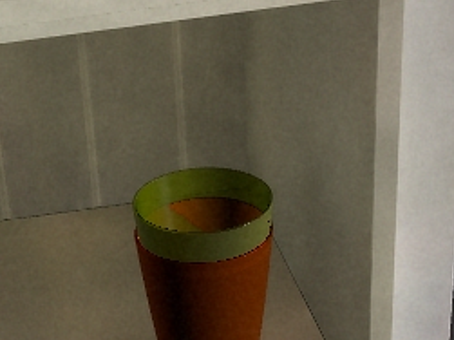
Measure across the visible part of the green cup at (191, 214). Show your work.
Real span ≈ 7.3 cm
Opposite edges: (133, 214), (270, 214)
Span in the image = 270 - 133 = 137 px
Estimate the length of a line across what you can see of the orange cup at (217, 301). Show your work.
Real span ≈ 6.5 cm
Opposite edges: (148, 304), (265, 299)
Span in the image = √((265 - 148)² + (304 - 299)²) = 117 px
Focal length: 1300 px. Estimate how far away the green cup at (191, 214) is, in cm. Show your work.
Depth = focal length · real span / span in the image = 1300 · 7.3 / 137 = 69.3 cm
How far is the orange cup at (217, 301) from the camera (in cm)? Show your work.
Depth = focal length · real span / span in the image = 1300 · 6.5 / 117 = 72.2 cm
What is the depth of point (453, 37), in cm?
91.7
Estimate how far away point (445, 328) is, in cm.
105.1
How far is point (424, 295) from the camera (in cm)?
103.1
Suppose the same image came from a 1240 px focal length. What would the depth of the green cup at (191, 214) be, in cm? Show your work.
Depth = focal length · real span / span in the image = 1240 · 7.3 / 137 = 66.1 cm
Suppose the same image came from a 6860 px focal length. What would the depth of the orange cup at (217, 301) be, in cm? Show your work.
Depth = focal length · real span / span in the image = 6860 · 6.5 / 117 = 381.1 cm
